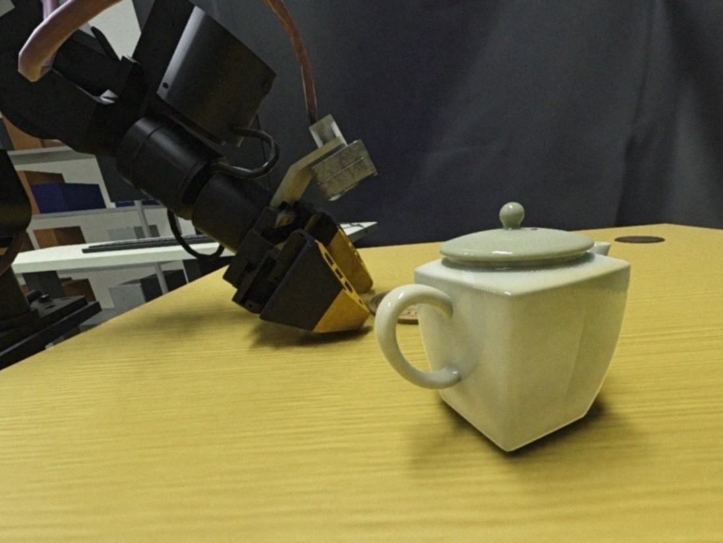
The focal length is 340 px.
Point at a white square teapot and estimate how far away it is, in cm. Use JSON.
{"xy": [477, 327], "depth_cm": 10.7}
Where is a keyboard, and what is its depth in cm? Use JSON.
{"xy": [158, 243], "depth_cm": 94.1}
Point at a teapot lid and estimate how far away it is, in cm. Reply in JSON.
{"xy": [486, 249], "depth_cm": 10.7}
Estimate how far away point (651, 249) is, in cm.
42.5
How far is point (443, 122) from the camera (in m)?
1.03
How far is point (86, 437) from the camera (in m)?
0.16
